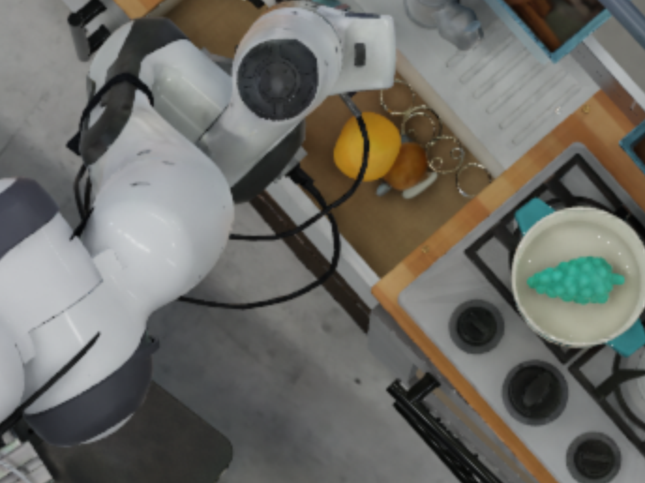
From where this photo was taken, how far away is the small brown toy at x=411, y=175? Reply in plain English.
4.05 m, roughly.
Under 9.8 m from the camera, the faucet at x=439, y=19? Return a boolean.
True
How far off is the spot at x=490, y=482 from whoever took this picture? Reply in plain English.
Somewhere near 4.02 m.
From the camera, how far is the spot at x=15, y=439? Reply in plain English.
Maybe 3.77 m.
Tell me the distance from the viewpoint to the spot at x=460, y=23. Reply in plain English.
Its depth is about 3.95 m.
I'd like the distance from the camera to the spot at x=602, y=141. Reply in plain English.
It's 4.00 m away.
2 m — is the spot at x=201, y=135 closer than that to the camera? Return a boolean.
False
